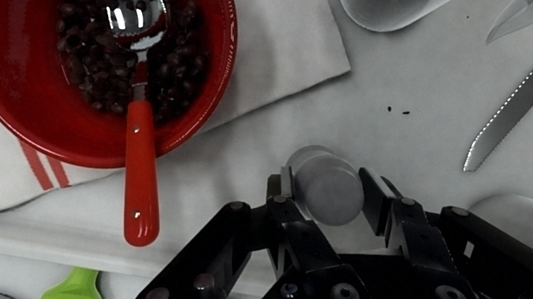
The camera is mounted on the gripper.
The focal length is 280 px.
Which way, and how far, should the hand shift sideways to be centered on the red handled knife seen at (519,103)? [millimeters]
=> 164 mm to the right
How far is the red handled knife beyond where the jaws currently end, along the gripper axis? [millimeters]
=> 74 mm
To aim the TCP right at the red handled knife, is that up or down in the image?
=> up
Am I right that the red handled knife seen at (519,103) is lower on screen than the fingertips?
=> no
